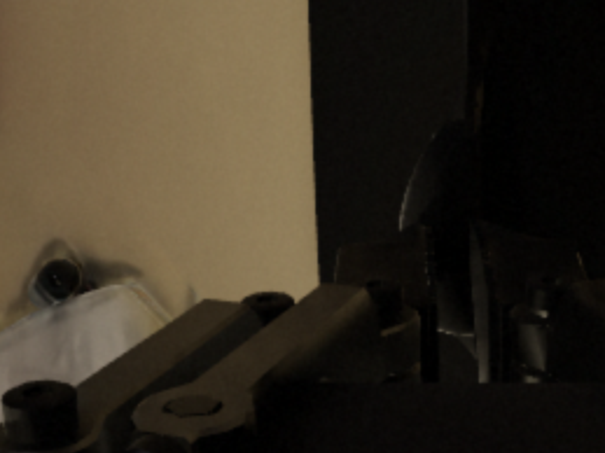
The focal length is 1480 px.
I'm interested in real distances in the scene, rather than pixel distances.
direct distance the spot at (381, 131)–the spot at (505, 402): 29.5 cm
sensor-to-spot at (260, 440) distance: 14.0 cm
the spot at (547, 430) depth value: 14.1 cm
depth at the spot at (494, 421): 14.3 cm
